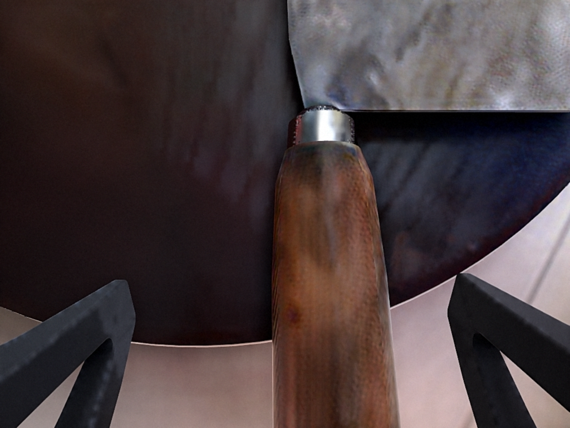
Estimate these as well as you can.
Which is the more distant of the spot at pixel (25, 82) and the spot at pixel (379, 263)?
The spot at pixel (25, 82).
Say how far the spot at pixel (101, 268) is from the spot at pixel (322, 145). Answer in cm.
Approx. 8.8 cm.
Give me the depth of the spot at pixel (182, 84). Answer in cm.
Approx. 16.0 cm.
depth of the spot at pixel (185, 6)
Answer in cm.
Approx. 16.6 cm.
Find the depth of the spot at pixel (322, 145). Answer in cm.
Approx. 12.7 cm.
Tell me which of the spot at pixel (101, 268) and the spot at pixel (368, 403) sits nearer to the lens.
The spot at pixel (368, 403).
